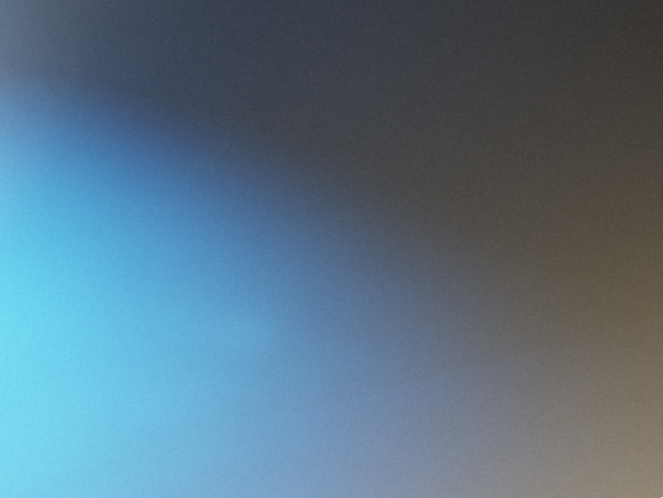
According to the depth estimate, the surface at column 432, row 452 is 253 cm from the camera.
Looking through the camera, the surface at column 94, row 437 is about 209 cm away.
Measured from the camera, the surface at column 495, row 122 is 176 cm away.
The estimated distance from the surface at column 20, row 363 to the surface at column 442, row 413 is 89 cm.
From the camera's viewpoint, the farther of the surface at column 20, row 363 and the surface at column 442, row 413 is the surface at column 442, row 413.
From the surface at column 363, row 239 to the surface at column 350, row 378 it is 40 cm.
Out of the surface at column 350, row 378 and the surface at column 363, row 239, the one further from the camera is the surface at column 350, row 378.
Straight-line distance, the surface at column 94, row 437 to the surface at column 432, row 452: 76 cm.
